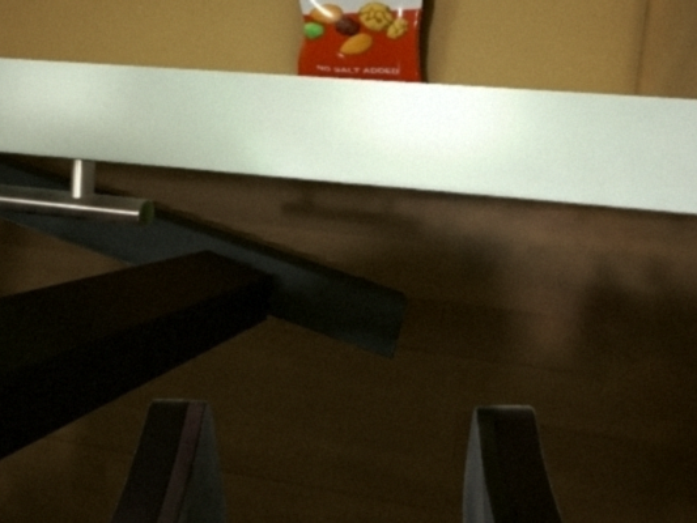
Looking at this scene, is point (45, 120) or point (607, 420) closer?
point (45, 120)

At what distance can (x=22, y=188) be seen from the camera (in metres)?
0.337

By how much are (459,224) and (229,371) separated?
1.120ft

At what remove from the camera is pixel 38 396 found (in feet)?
1.475

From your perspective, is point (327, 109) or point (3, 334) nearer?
point (327, 109)

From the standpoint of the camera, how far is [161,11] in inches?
17.95

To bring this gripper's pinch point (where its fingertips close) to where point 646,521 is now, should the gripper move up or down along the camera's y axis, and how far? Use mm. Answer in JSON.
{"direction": "down", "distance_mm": 268}

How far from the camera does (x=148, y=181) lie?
94.5cm

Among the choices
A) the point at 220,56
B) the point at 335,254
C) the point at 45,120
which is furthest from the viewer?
the point at 335,254

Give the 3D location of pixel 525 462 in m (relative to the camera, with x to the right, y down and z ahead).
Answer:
(0.019, 0.021, 0.080)

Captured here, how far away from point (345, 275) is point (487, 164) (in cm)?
70.0

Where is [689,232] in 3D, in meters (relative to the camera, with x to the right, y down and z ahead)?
(0.362, -0.031, 0.794)

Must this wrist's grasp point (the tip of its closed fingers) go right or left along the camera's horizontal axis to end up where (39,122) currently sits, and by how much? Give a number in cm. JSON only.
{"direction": "left", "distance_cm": 6.1}

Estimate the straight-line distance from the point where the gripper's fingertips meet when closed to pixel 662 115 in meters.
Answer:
0.077

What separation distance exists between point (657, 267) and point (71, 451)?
2.542 ft

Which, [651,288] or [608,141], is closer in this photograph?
[608,141]

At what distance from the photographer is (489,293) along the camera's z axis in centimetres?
85.6

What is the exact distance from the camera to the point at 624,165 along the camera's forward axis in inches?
4.99

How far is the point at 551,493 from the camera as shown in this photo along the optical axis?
7.6cm

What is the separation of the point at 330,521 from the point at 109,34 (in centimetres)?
67.2

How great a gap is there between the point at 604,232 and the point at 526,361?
0.169 meters

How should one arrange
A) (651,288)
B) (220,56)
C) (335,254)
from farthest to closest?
1. (335,254)
2. (651,288)
3. (220,56)

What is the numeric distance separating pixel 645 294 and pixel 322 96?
0.753 metres

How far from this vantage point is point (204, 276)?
0.726 m

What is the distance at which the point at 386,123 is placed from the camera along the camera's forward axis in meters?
0.136

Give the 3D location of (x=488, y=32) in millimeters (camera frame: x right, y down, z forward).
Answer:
(76, -125, 410)

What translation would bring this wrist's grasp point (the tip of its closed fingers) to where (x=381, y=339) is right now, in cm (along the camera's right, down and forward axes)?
(3.5, 5.8, 70.8)
